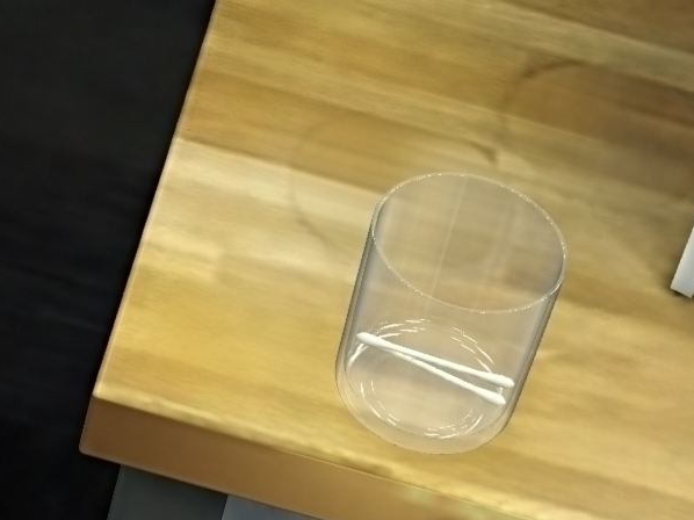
Input: Before I go further, how long is the clear jar? Answer in m.
Output: 0.13
Input: Could you estimate how far the clear jar is from the camera? Answer in m.
Output: 2.16
Input: How wide is the clear jar, so I know how far to open the claw? Answer in m.
Output: 0.09
